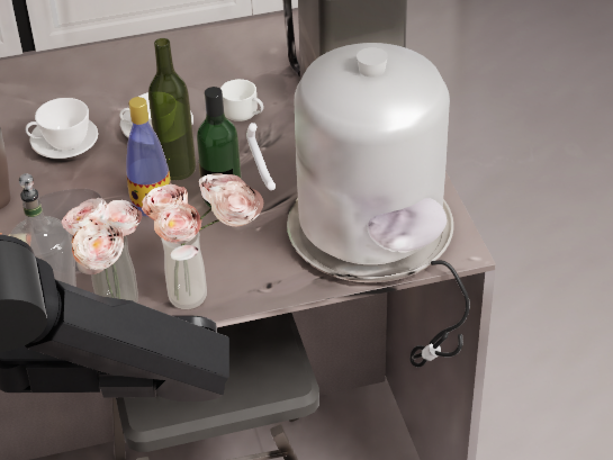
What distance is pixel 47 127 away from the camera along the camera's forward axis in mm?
2607

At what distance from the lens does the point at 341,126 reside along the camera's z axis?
2.112m

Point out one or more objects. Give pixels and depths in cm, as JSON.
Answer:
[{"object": "olive green wine bottle", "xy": [178, 134], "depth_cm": 244.8}]

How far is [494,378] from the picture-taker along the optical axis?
129.77 inches

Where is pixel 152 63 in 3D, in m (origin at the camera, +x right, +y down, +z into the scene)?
(-0.327, -0.353, 2.812)

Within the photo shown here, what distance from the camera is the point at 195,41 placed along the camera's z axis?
2.870 m

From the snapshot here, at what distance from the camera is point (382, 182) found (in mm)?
2161

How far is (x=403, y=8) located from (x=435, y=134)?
0.432m

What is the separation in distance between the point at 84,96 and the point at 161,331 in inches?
40.62

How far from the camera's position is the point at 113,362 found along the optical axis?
1.773 m

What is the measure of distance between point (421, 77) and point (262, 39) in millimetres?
768

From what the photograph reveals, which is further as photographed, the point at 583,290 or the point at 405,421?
the point at 583,290

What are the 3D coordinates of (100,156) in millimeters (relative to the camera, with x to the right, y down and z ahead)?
(-402, -143, 2583)

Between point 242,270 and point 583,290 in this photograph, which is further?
point 583,290

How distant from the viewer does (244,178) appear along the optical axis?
8.279ft

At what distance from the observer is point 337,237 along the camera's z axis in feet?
7.423

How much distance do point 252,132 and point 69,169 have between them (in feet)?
1.614
